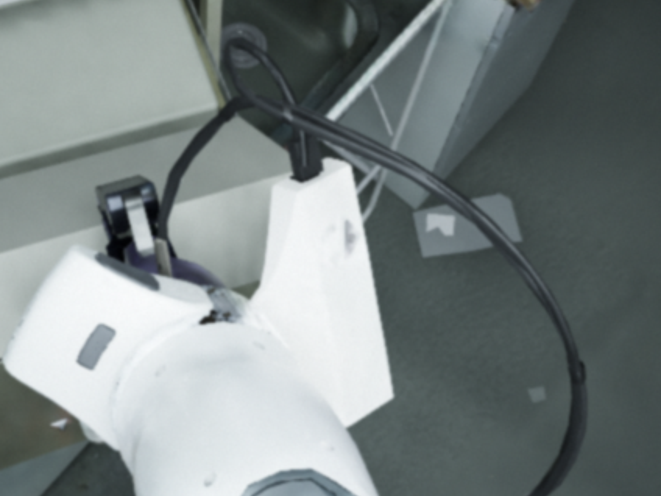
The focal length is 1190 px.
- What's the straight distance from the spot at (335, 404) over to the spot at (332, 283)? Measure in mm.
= 66
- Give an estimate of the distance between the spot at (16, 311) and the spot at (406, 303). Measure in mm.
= 2008
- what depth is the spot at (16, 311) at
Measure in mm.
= 685
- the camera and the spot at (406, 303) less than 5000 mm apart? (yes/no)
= yes
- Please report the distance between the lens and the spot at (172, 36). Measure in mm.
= 1053
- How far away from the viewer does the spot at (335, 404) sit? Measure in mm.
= 604
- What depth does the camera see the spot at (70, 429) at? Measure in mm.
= 1094
